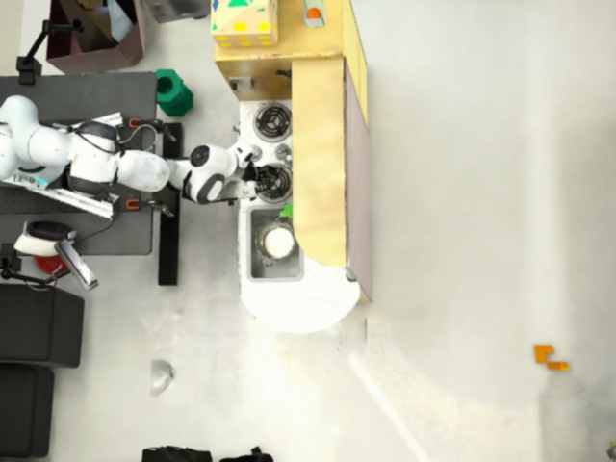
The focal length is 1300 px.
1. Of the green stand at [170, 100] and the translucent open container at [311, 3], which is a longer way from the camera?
The green stand
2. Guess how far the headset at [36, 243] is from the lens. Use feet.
13.2 ft
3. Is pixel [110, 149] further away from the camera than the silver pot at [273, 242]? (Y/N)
N
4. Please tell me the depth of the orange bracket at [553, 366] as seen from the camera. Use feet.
15.1 ft
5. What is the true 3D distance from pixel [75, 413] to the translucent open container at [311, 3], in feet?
6.1 ft
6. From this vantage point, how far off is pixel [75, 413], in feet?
15.7 ft
